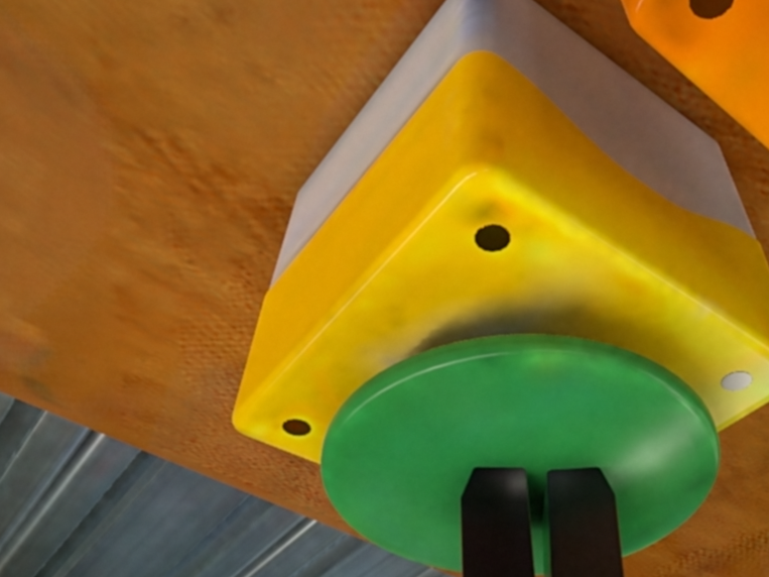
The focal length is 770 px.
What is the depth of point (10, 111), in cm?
16.5
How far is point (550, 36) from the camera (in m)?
0.141
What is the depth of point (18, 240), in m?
0.189
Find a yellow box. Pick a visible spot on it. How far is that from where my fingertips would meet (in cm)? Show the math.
Where the fingertips would meet: pixel (528, 499), depth ≈ 11.3 cm
Yellow box: pixel (502, 282), depth ≈ 10.9 cm
Forward = object depth − fingertip depth = 10.9 − 11.3 = -0.4 cm
Right of the fingertips ≈ -0.4 cm
Down from the fingertips ≈ -3.2 cm
Straight-line distance = √(forward² + right² + down²) = √((-0.4)² + (-0.4)² + (-3.2)²) = 3.2 cm
